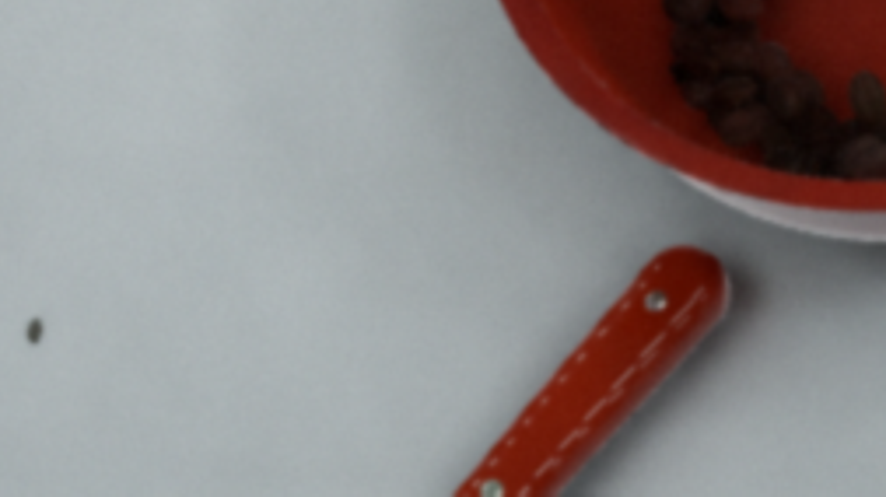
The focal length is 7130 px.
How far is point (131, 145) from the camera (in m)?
1.421
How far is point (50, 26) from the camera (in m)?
1.440
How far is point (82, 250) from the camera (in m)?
1.407
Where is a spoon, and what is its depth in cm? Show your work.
Location: (632, 355)
Edge pixels: (564, 360), (630, 416)
Size in pixels = sqrt((630 - 564)^2 + (416 - 360)^2) = 87 px
Real size ≈ 1.7 cm
Distance from the camera = focal length * real size / size in pixels = 7130 * 1.7 / 87 = 139.3 cm
